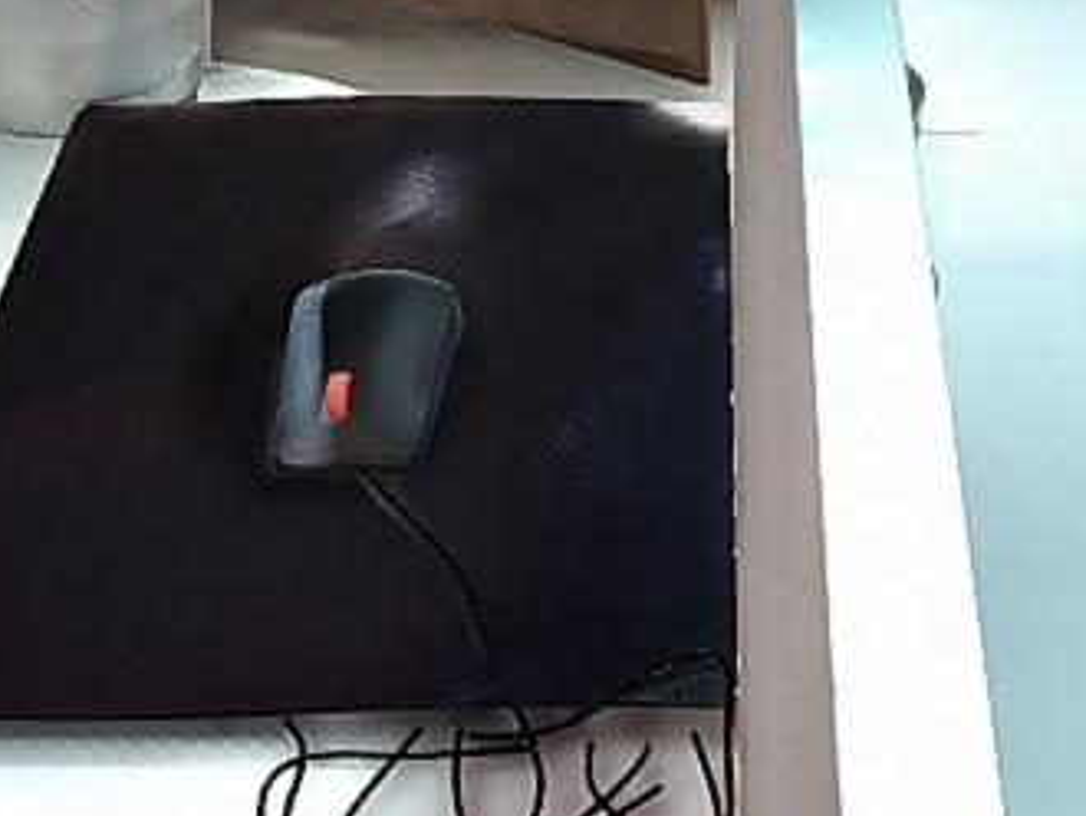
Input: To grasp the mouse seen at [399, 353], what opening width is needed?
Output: around 6 cm
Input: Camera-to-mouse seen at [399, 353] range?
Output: around 82 cm
